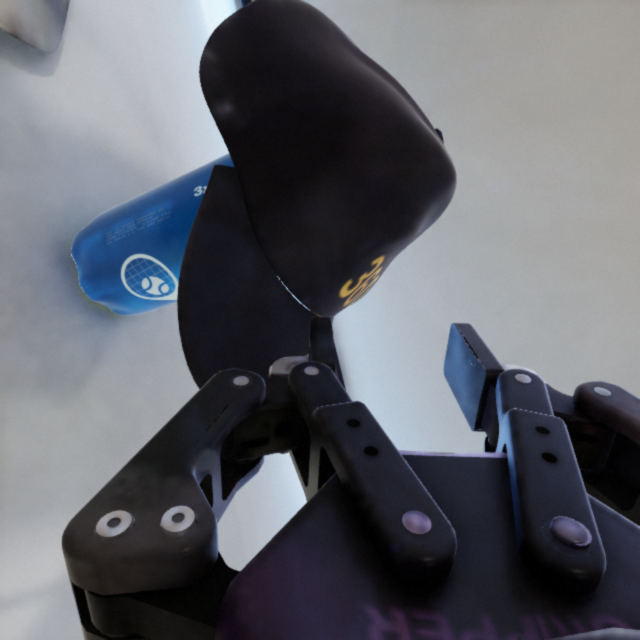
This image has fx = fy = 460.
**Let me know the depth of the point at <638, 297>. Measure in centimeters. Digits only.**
44.3

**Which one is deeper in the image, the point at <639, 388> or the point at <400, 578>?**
point at <639, 388>

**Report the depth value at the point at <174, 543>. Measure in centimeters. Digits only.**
7.3

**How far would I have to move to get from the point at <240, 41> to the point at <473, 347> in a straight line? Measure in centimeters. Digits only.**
17.6

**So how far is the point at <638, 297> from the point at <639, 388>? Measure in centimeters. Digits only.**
8.7

